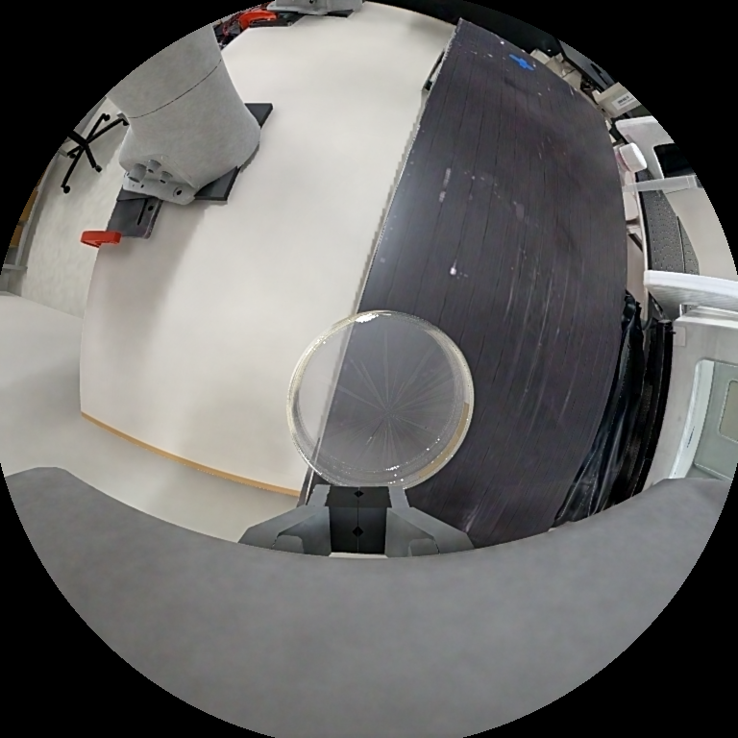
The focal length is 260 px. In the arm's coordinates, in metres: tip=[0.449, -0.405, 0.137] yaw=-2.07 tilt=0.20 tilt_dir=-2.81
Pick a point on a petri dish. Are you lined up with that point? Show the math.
Petri dish: pixel (373, 430)
Going straight down, the gripper lands at: (349, 455)
Error right in the picture ~ 0.011 m
Error up in the picture ~ 0.013 m
Picture right, in the arm's axes = (cos(yaw), sin(yaw)) = (cos(-2.07), sin(-2.07)) = (-0.479, -0.878)
Picture up, in the arm's axes = (-sin(yaw), cos(yaw)) = (0.878, -0.479)
Move = error right * picture right + error up * picture up = 0.011 * (-0.479, -0.878) + 0.013 * (0.878, -0.479) = (0.006, -0.016) m
Target = tip + move = (0.449, -0.405) + (0.006, -0.016) = (0.455, -0.421) m
Length of the move = sqrt(0.006**2 + (-0.016)**2) = 0.017 m
Lined up (within 0.02 m)? 0.017 < 0.02, so yes
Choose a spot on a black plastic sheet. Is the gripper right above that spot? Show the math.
Black plastic sheet: pixel (600, 478)
Going straight down, the gripper lands at: (349, 455)
Error right in the picture ~ 0.282 m
Error up in the picture ~ -0.091 m
Picture right, in the arm's axes = (cos(yaw), sin(yaw)) = (cos(-2.07), sin(-2.07)) = (-0.479, -0.878)
Picture up, in the arm's axes = (-sin(yaw), cos(yaw)) = (0.878, -0.479)
Move = error right * picture right + error up * picture up = 0.282 * (-0.479, -0.878) + (-0.091) * (0.878, -0.479) = (-0.215, -0.204) m
Target = tip + move = (0.449, -0.405) + (-0.215, -0.204) = (0.234, -0.609) m
Length of the move = sqrt((-0.215)**2 + (-0.204)**2) = 0.296 m
Lined up (within 0.02 m)? 0.296 >= 0.02, so no
